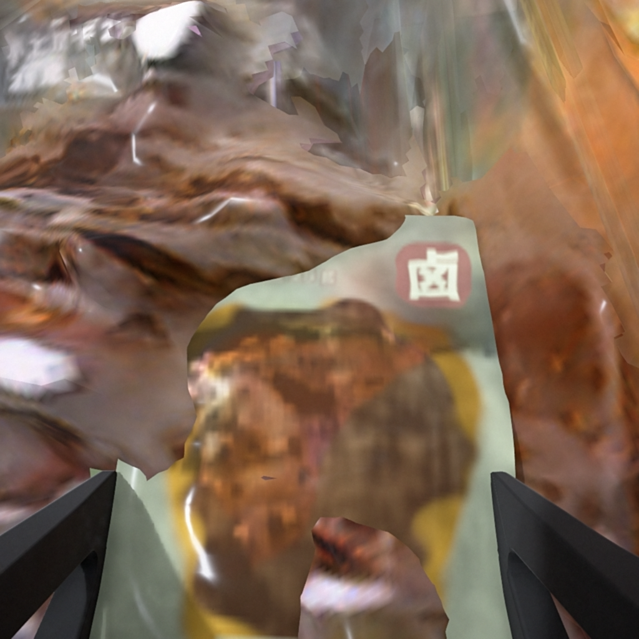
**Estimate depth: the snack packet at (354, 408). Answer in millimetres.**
The camera sees the snack packet at (354, 408) at a depth of 115 mm.

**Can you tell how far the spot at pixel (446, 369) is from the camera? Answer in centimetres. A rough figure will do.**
In camera coordinates, the spot at pixel (446, 369) has a depth of 12 cm.

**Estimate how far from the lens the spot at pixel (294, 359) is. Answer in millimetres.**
From the lens, the spot at pixel (294, 359) is about 119 mm away.

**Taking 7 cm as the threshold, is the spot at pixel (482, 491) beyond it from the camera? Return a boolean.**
true

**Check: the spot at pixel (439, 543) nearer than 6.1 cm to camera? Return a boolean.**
false

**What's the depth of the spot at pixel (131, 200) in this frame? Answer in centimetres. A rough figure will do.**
The spot at pixel (131, 200) is at a depth of 12 cm.

